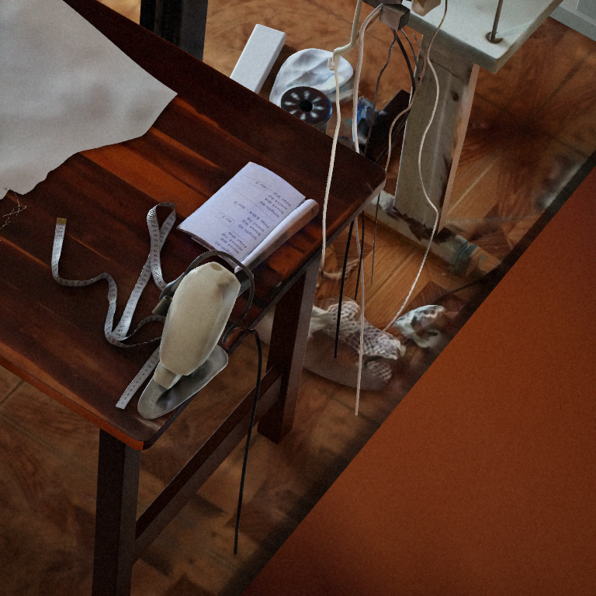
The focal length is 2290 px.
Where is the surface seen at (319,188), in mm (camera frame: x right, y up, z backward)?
(38, 195, -4106)

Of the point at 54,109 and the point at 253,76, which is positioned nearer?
the point at 54,109

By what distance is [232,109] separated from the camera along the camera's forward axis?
165.37 inches

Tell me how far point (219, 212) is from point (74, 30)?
0.513 m

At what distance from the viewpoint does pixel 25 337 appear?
151.50 inches

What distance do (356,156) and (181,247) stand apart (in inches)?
15.31

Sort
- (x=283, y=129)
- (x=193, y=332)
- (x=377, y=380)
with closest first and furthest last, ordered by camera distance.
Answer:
(x=193, y=332) → (x=283, y=129) → (x=377, y=380)

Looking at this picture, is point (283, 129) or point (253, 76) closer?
point (283, 129)

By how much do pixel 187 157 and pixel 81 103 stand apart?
22.3 centimetres

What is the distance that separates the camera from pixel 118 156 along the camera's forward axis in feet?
13.472

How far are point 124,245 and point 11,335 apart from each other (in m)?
0.274

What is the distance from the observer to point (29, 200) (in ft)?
13.209

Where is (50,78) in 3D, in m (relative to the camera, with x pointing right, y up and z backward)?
(-0.454, 0.401, -4.197)

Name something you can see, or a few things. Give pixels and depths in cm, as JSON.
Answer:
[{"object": "white measuring tape", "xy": [154, 265], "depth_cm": 395.5}, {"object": "dark power cord", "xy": [251, 331], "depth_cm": 389.7}, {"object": "white open notebook", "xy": [231, 214], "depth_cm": 401.4}]

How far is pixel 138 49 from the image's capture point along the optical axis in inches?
168.00

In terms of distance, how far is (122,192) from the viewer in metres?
4.057

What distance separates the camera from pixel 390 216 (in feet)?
16.626

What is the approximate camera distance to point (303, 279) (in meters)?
4.302
